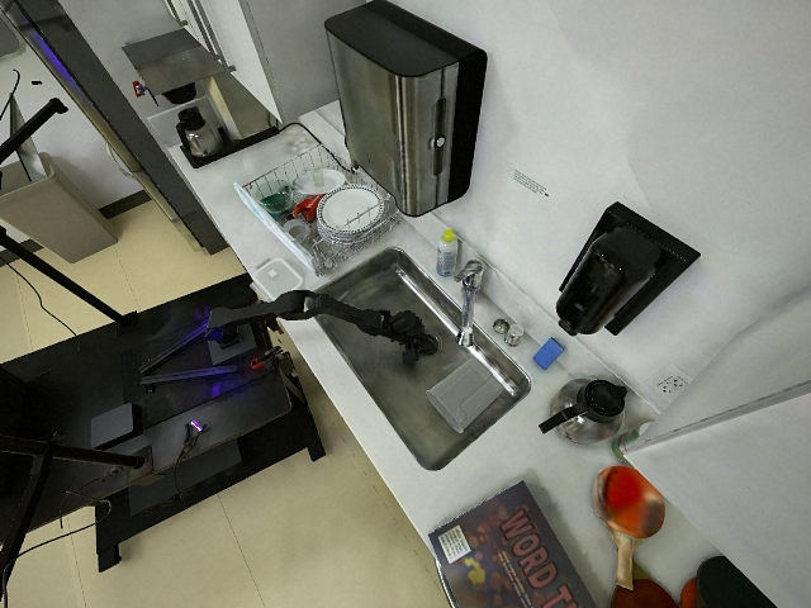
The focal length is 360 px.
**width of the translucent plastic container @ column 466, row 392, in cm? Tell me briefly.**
roughly 15cm

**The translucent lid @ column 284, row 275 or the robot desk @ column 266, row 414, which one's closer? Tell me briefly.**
The robot desk, by the look of it.

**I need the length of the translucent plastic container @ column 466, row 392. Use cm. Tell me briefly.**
Around 22cm long.

